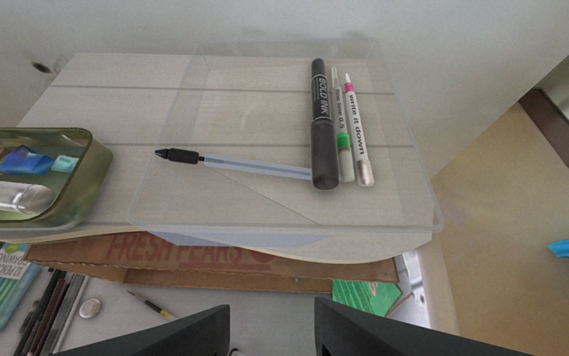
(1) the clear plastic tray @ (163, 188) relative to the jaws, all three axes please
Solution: Left: 3.0 inches / up: 1.7 inches / forward: 2.9 inches.
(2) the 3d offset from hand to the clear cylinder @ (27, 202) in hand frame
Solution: Left: 5.2 inches / up: 1.4 inches / forward: 1.7 inches.
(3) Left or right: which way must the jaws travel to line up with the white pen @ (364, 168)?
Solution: Right.
